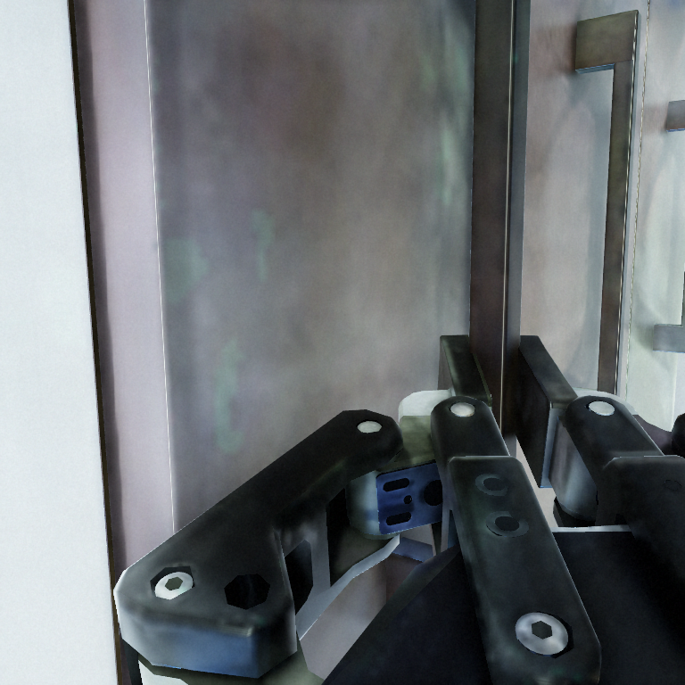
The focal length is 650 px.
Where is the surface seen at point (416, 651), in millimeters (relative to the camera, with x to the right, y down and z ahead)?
(9, 37, 78)

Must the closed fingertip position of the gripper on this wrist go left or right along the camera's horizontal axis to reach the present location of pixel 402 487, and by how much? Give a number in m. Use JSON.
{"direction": "left", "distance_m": 0.026}

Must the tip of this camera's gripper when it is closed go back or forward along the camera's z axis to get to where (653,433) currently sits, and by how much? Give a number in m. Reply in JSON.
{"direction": "back", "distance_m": 0.044}

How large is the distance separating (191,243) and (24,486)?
0.047 meters

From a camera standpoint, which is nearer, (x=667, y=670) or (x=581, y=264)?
(x=667, y=670)

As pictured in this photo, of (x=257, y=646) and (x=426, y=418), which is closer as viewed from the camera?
(x=257, y=646)

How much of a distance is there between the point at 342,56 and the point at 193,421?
0.281 ft

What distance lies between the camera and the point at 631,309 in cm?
50.1

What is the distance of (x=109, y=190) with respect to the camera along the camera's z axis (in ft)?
0.369

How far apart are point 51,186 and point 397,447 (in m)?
0.072

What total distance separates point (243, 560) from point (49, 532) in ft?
0.131

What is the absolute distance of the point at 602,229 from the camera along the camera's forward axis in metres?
0.409

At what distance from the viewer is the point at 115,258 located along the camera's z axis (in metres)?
0.114

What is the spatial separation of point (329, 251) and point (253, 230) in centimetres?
2.5

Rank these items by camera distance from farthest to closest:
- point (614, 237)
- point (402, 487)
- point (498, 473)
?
point (614, 237) → point (402, 487) → point (498, 473)

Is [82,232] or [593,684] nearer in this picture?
[593,684]

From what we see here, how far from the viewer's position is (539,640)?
7.0 cm

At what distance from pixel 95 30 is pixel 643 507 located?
113mm

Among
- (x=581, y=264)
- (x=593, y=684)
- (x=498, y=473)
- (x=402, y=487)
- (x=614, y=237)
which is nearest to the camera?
(x=593, y=684)

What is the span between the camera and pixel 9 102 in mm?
96

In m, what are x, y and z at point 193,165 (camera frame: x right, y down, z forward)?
(-0.026, -0.030, 0.112)

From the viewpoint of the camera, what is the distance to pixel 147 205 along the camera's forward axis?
0.352 ft

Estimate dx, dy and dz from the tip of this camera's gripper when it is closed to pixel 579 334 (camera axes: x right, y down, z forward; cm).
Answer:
(10.3, -1.2, 21.4)

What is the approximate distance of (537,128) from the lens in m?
0.299

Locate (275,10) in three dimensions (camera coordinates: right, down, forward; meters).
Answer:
(-0.013, -0.064, 0.125)

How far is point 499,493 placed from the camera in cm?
9.4

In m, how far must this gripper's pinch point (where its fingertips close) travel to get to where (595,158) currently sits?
0.265
